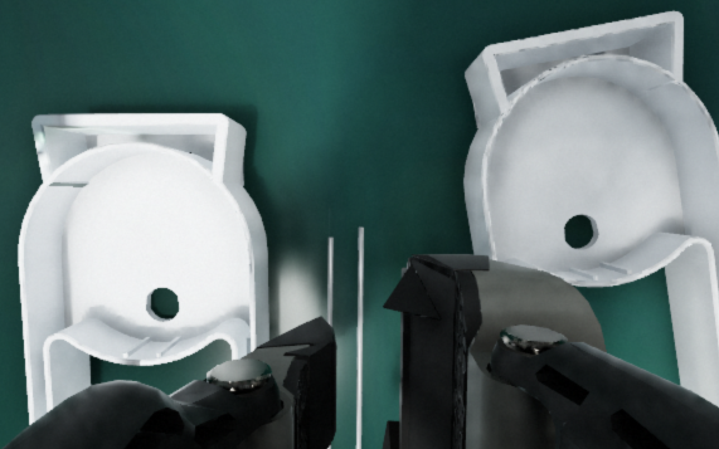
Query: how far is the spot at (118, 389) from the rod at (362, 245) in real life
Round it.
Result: about 4 inches
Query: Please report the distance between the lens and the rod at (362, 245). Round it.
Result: about 5 inches
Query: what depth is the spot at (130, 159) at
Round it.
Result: about 5 inches
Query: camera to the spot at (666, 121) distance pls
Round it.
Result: about 5 inches
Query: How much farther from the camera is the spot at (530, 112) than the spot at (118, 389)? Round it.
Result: about 4 inches
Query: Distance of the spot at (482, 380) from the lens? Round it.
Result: about 2 inches
